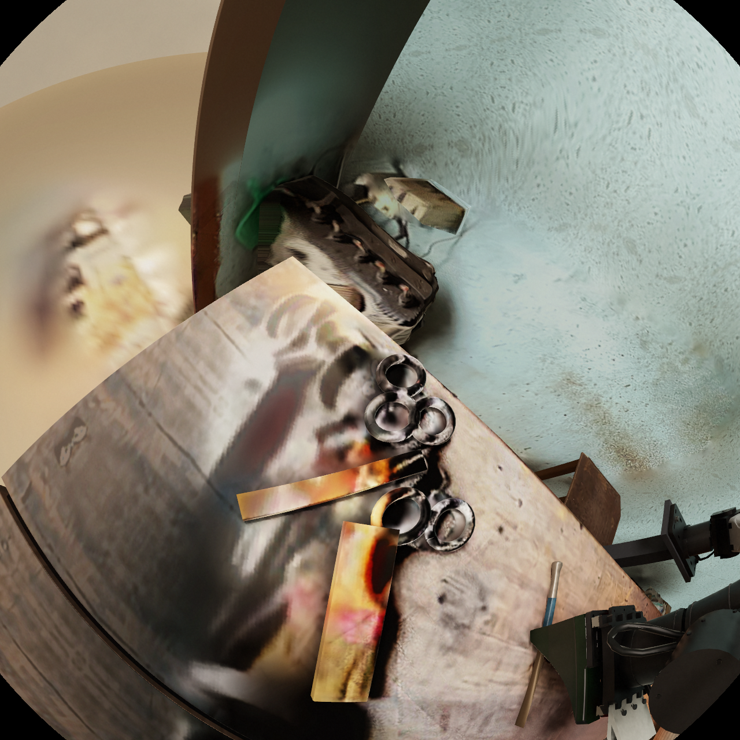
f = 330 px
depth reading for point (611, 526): 785 mm
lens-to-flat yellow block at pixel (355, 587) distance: 187 mm
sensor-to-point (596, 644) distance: 148 mm
